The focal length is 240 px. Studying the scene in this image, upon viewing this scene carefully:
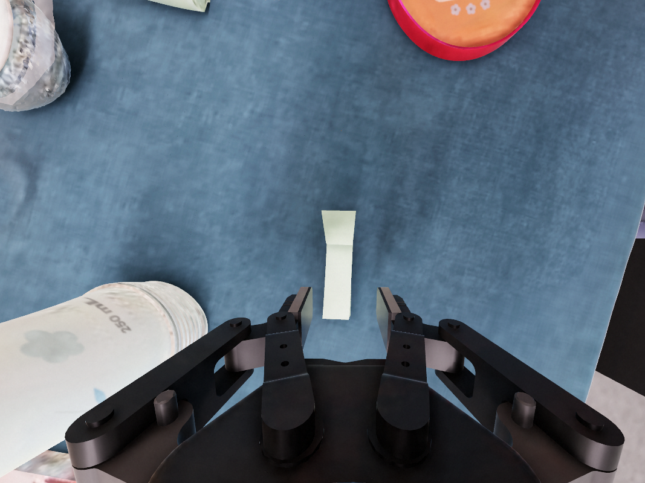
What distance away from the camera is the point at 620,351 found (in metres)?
0.194

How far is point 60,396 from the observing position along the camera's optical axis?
0.106 metres

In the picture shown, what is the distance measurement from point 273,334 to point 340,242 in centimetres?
8.8

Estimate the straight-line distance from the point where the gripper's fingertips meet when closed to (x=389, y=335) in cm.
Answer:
3.9

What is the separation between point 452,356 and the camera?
0.097 m

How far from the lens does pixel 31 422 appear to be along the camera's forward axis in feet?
0.324

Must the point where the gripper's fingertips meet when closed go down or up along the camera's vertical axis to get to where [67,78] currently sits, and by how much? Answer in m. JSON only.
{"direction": "up", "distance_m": 0.164}

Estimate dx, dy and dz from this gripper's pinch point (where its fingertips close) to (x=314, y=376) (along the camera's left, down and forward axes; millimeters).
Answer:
(18, 3, -74)

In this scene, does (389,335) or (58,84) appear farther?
(58,84)

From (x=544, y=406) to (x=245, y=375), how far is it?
0.105 m

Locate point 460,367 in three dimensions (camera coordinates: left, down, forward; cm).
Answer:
(-6.0, 5.4, 9.7)

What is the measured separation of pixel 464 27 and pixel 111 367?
11.84 inches

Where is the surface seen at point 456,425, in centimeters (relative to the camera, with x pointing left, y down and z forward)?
(-3.4, 4.6, 5.7)

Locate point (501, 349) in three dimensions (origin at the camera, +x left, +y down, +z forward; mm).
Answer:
(-67, 40, 82)

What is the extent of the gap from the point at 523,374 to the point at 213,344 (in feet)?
0.351

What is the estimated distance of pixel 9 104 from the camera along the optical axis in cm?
19.3

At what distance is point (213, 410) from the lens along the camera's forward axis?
9.2 cm

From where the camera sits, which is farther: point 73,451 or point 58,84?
point 58,84

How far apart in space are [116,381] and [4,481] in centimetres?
18.3

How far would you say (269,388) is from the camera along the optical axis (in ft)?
0.205

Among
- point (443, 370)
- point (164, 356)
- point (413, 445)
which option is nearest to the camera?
point (413, 445)

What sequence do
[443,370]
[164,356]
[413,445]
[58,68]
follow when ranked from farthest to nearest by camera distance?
[58,68]
[164,356]
[443,370]
[413,445]

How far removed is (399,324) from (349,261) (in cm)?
8.0

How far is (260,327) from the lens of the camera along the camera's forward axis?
11.5 centimetres

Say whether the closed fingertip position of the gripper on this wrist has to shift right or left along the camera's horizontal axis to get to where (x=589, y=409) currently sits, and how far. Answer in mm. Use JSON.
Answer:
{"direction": "right", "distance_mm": 55}

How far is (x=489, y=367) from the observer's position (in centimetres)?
7.5
